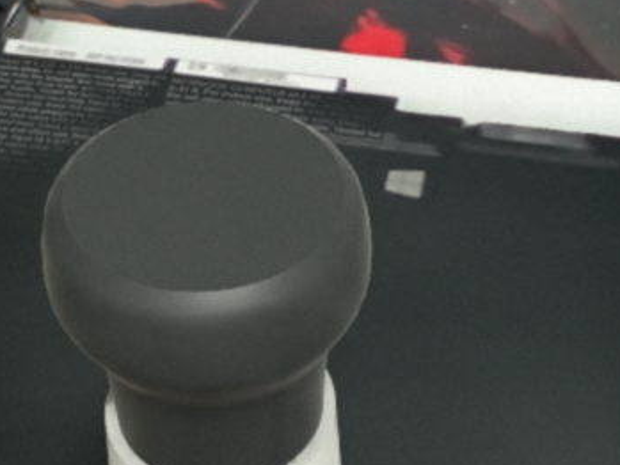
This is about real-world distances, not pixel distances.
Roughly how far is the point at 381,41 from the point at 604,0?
0.065 metres

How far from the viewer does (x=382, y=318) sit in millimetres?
298

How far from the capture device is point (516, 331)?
0.972 ft

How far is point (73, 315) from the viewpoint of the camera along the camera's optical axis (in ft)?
0.238

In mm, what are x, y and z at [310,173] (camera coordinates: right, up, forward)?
(0, 3, 76)

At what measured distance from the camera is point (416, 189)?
0.320 m

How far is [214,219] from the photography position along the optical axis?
7.3cm

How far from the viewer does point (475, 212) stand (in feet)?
1.038

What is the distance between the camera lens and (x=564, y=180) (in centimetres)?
32.3

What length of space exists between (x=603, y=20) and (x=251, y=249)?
0.329m

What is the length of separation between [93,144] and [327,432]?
0.024m

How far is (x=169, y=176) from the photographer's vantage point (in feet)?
0.249

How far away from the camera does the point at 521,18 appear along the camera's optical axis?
38.4 centimetres

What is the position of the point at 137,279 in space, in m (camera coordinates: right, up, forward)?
(-0.009, -0.002, 0.070)

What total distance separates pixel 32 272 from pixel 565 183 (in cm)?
12.6

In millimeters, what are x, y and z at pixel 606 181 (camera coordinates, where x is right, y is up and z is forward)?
(70, 12, 322)
